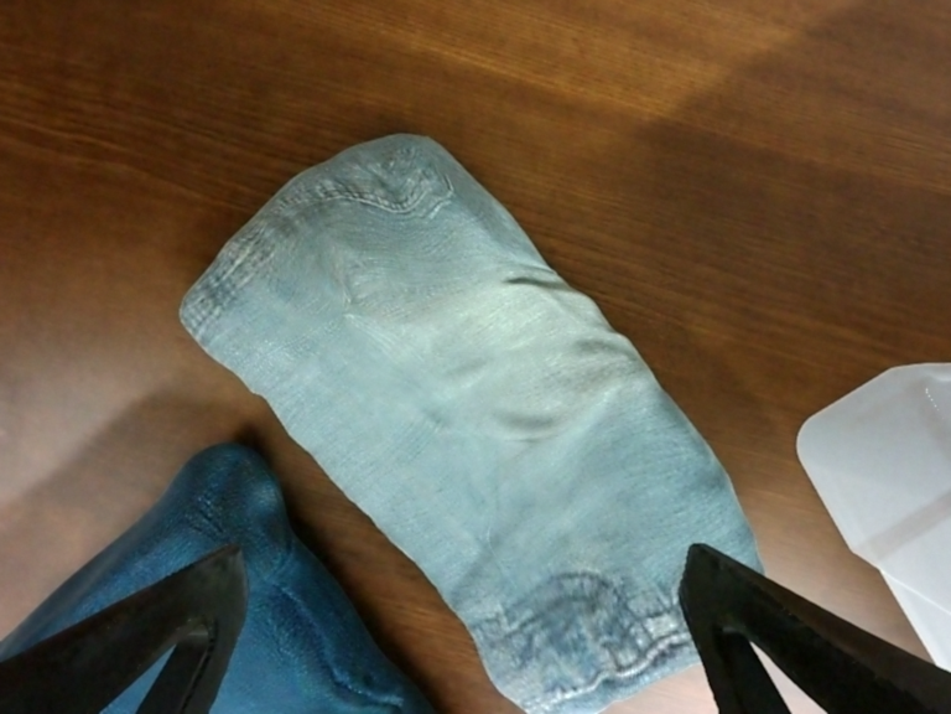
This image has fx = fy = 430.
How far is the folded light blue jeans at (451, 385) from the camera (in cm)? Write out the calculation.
Real size ≈ 24.3 cm
Edges: (281, 188), (693, 665)
Size in pixels = √((693 − 281)² + (665 − 188)²) = 630 px
Distance = focal length × real size / size in pixels = 430 × 24.3 / 630 = 16.6 cm
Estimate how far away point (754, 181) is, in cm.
22.4
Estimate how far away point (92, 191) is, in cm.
21.9
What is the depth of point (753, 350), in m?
0.22
